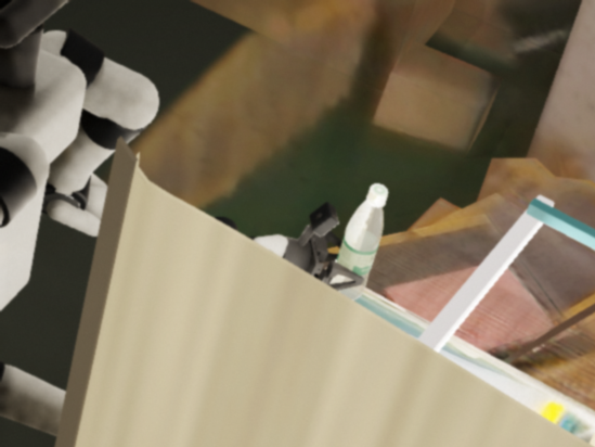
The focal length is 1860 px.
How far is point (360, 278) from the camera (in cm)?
310.3
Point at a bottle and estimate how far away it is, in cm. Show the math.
Position in the image: (360, 235)
Edge pixels: (341, 244), (374, 255)
Apparent size = √((374 − 341)² + (255 − 244)²) = 35 px
Physical size ≈ 5.8 cm
Distance = focal length × physical size / apparent size = 1860 × 5.8 / 35 = 308.2 cm
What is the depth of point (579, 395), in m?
3.532
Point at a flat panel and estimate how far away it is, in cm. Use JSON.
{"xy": [565, 279], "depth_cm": 373.7}
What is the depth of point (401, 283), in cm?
359.1
